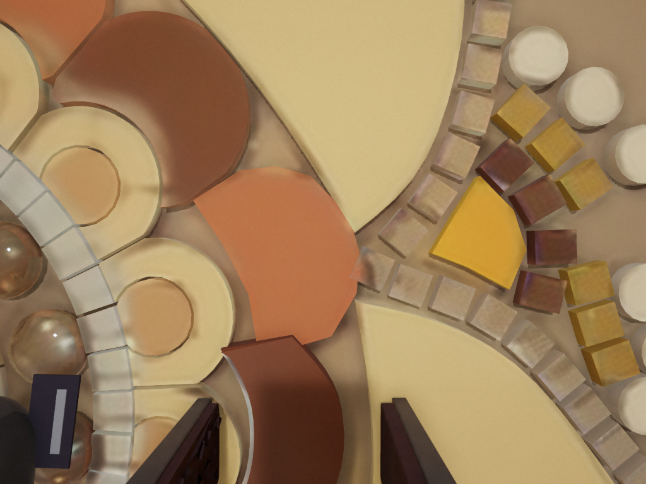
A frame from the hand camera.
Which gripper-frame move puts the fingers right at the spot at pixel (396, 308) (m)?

0.024m right, then 0.031m up, then 0.006m forward

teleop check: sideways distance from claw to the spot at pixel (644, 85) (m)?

0.089m right

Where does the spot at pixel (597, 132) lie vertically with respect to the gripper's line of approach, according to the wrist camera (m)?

0.077m up

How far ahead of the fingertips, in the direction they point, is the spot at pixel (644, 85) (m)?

approx. 0.008m

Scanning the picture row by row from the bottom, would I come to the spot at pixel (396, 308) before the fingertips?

no

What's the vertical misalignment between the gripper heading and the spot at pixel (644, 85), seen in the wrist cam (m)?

0.090m up

